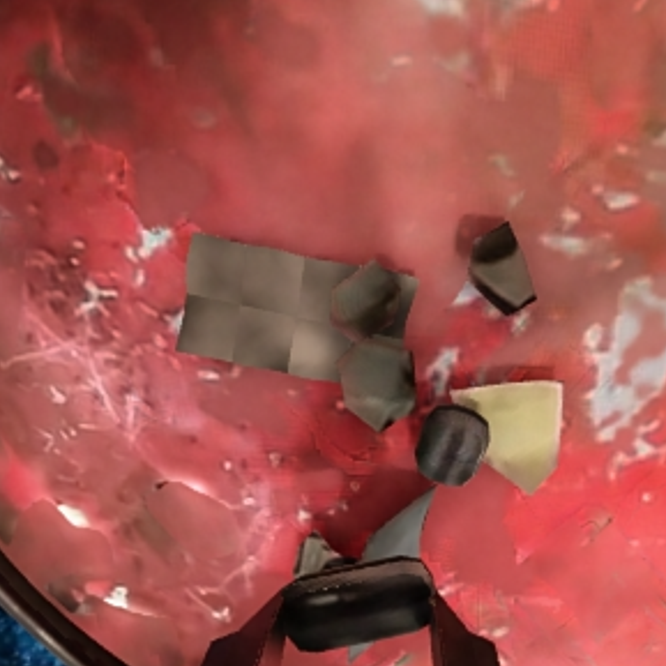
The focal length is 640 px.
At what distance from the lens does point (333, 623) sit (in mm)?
148

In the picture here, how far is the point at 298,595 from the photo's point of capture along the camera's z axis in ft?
0.489

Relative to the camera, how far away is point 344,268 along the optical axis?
0.195 m

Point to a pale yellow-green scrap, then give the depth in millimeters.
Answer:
(528, 429), 195 millimeters

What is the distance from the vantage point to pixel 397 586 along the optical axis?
0.148 m

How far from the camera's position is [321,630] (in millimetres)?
148

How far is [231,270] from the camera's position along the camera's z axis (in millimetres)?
198

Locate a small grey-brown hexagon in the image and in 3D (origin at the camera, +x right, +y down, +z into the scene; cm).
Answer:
[356,307], at (0.8, -0.4, 18.7)

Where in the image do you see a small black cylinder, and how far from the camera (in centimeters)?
(353,602), 14.8 centimeters

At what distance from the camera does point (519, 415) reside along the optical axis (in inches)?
7.63

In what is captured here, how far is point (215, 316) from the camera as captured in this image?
0.200 m

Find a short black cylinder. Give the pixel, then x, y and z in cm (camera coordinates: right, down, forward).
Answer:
(450, 441), at (3.6, 3.4, 18.5)
